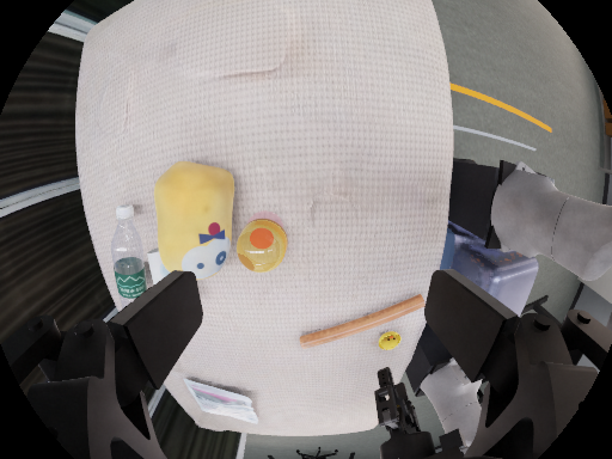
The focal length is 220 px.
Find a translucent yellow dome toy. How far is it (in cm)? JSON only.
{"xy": [263, 244], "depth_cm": 27.7}
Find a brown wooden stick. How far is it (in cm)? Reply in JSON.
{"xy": [329, 336], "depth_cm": 36.6}
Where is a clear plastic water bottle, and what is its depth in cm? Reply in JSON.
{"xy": [122, 243], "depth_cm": 27.6}
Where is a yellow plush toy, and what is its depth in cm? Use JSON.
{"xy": [209, 189], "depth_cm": 25.6}
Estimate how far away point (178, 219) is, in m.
0.24
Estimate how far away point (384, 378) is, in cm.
27.4
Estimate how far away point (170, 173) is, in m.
0.24
